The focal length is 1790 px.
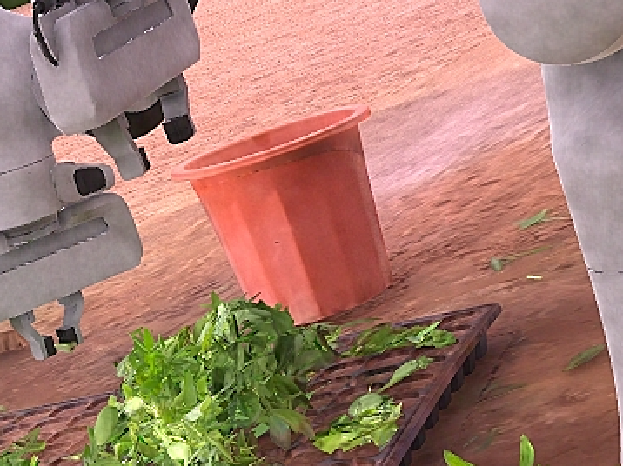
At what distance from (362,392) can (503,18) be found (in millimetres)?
481

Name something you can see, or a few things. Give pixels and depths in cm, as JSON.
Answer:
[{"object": "orange plastic pot", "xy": [336, 268], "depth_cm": 186.9}, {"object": "green leafy cutting", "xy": [341, 428], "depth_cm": 132.9}]

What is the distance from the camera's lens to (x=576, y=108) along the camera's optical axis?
1.163 meters

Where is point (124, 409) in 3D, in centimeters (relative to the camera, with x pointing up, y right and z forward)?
(-13.7, -14.5, 137.9)

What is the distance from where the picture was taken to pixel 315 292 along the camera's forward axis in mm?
1869

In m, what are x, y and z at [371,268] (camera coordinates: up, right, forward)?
(-0.038, 0.063, 1.897)

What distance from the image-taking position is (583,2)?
3.354 feet

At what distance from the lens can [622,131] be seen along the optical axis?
1122mm

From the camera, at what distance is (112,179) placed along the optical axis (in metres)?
1.537

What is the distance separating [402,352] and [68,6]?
0.487 m

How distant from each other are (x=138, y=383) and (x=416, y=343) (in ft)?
0.820

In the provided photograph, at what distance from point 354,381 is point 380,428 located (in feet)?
0.586

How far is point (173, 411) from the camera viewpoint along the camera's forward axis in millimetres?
1322

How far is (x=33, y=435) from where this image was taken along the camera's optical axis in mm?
1608

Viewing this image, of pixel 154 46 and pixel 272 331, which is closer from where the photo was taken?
pixel 154 46

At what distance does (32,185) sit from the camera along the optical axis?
147.6cm

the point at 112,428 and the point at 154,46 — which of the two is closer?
the point at 154,46
